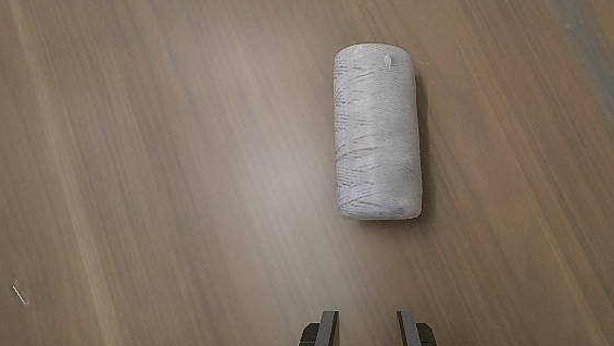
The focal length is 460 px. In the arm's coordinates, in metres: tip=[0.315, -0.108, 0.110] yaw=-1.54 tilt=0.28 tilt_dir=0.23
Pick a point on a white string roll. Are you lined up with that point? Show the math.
White string roll: pixel (365, 70)
Spot straight below the gripper: (376, 300)
Offset right in the image ≈ -0.004 m
Offset up in the image ≈ 0.131 m
Image right, in the arm's axes = (cos(yaw), sin(yaw)) = (cos(-1.54), sin(-1.54)) = (0.031, -1.000)
Image up, in the arm's axes = (-sin(yaw), cos(yaw)) = (1.000, 0.031)
Move = offset right × image right + offset up × image up = -0.004 × (0.031, -1.000) + 0.131 × (1.000, 0.031) = (0.131, 0.008) m
Goal = tip + move = (0.315, -0.108) + (0.131, 0.008) = (0.446, -0.100) m
Length of the move = √(0.131² + 0.008²) = 0.131 m
Lined up (within 0.02 m)? 0.131 ≥ 0.02, so no
